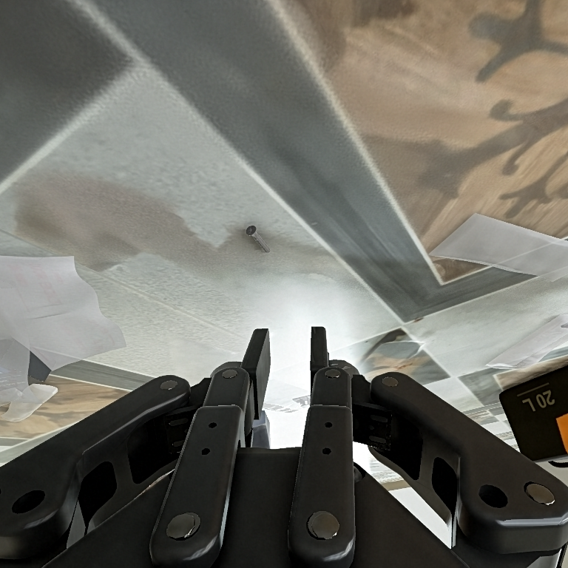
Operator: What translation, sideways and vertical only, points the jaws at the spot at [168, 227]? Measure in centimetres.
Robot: Left: 7 cm, up: 5 cm.
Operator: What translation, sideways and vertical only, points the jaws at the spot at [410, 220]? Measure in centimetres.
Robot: Right: 7 cm, up: 5 cm.
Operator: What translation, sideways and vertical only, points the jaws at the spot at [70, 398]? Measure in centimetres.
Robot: Left: 26 cm, down: 17 cm.
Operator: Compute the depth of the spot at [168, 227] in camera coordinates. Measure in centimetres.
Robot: 20 cm.
